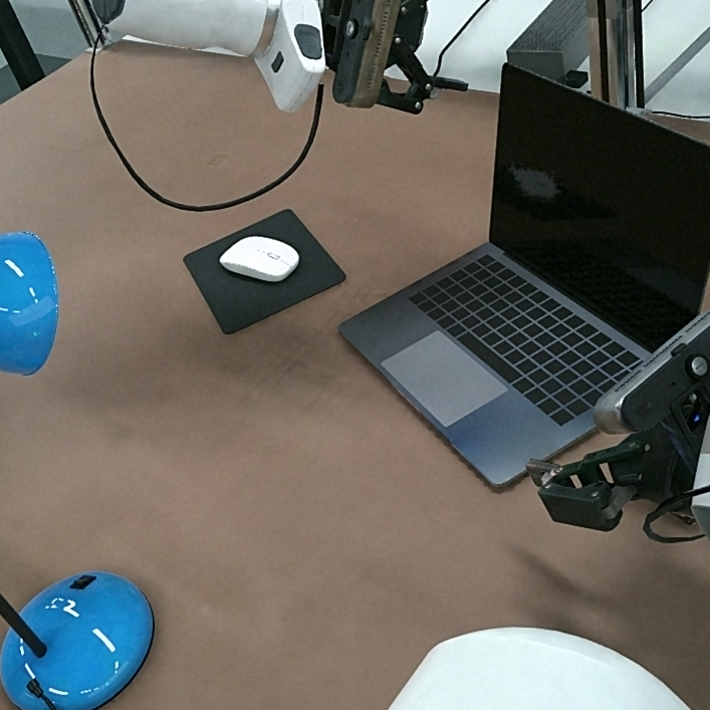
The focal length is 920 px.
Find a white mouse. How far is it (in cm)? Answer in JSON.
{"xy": [282, 256], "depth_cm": 114.6}
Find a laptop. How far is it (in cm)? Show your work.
Pixel: (603, 233)
Edge pixels: (444, 437), (645, 118)
Apparent size = sqrt((645 - 444)^2 + (437 - 118)^2) = 377 px
Physical size ≈ 33.4 cm
Distance = focal length * physical size / apparent size = 920 * 33.4 / 377 = 81.5 cm
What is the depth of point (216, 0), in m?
0.733
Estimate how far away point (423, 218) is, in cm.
116.0
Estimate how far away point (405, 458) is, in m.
0.877
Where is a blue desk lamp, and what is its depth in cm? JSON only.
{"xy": [16, 293], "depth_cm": 65.3}
